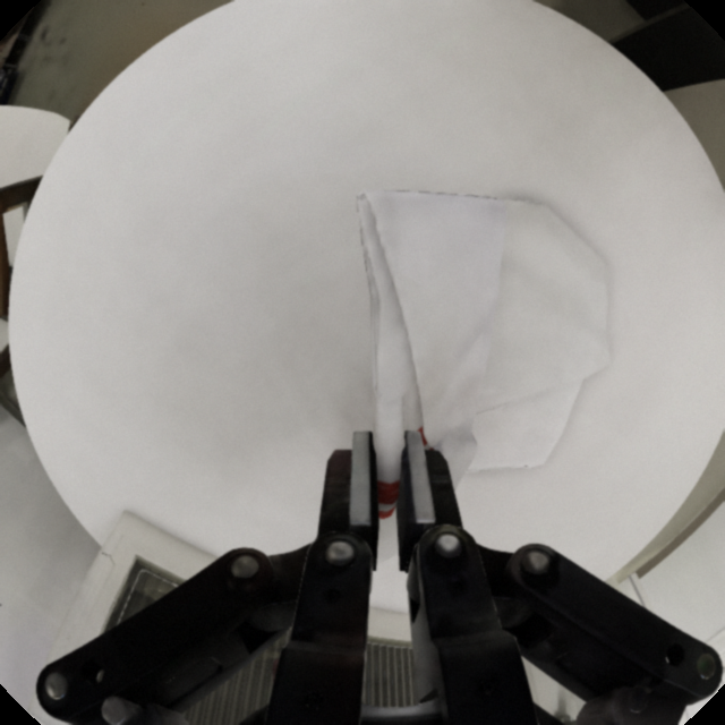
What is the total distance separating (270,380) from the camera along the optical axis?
0.217 meters

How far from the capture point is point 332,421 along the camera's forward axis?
0.231 meters

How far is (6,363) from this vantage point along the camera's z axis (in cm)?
41.7

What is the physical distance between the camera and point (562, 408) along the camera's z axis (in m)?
0.215

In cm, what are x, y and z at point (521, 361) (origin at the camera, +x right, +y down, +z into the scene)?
(10.1, 0.0, 19.5)

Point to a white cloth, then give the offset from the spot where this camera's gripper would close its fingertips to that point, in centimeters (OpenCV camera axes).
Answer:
(525, 314), offset (9.1, -5.9, 8.0)

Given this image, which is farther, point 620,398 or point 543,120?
point 620,398

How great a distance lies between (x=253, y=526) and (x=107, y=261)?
264 mm

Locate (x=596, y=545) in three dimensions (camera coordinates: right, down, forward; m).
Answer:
(0.318, 0.249, 0.328)

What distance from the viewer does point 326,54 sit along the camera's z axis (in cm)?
13.0

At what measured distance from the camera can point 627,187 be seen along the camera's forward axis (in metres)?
0.155

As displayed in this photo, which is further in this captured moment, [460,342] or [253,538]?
[253,538]

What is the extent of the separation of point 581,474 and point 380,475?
0.926ft

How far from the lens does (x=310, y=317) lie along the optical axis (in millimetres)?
199

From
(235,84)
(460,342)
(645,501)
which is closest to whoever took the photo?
(460,342)

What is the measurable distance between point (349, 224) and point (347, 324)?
0.195ft

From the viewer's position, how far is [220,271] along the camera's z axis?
18.5 centimetres

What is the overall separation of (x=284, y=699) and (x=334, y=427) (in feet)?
0.675
